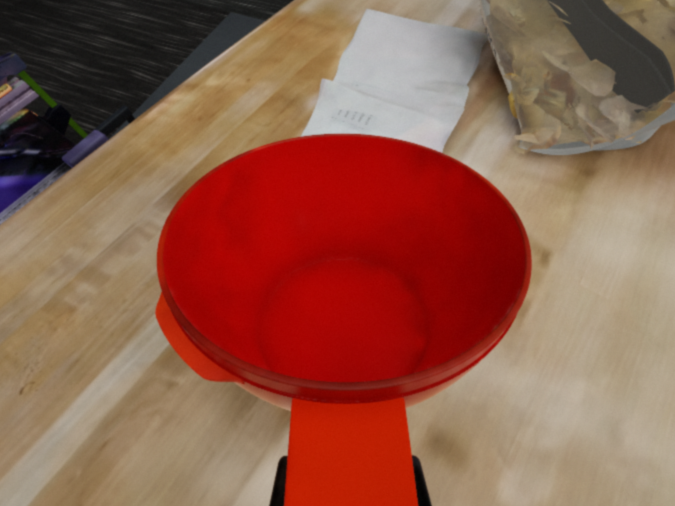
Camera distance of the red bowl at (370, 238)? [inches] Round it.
8
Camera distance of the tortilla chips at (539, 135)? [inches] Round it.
11
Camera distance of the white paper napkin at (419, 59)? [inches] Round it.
14
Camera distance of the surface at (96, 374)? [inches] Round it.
9
